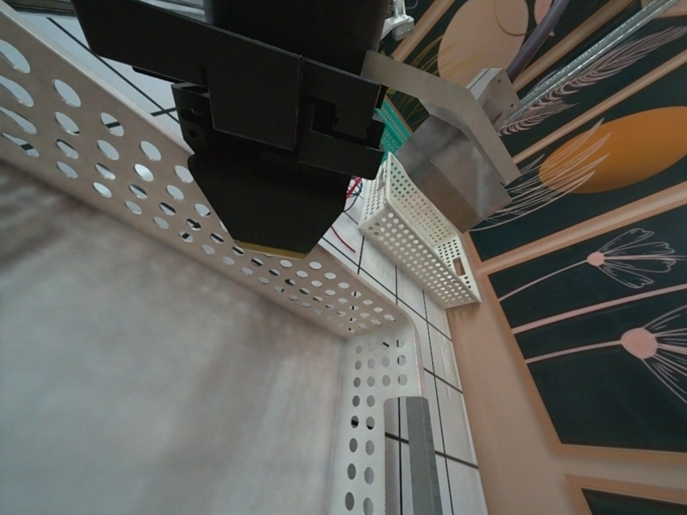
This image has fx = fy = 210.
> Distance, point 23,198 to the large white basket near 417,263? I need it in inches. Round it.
17in
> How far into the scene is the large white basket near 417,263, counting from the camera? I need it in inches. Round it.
16in
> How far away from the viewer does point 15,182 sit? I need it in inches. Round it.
4in
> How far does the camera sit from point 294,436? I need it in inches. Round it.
6in
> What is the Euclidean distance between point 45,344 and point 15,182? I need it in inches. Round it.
3in
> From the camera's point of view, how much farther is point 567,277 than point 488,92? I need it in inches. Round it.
12in
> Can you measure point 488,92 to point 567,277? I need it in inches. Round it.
19in
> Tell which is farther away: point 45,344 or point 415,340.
Point 415,340
